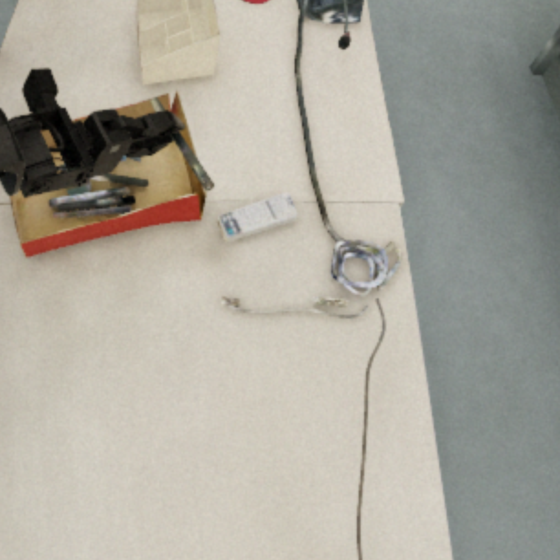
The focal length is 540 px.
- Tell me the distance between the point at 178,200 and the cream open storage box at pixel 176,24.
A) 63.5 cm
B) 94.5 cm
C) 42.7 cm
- C)
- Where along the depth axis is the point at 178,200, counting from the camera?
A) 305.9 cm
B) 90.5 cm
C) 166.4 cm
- B)
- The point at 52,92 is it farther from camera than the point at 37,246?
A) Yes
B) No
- B)
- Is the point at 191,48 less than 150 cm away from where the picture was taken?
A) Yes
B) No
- A)
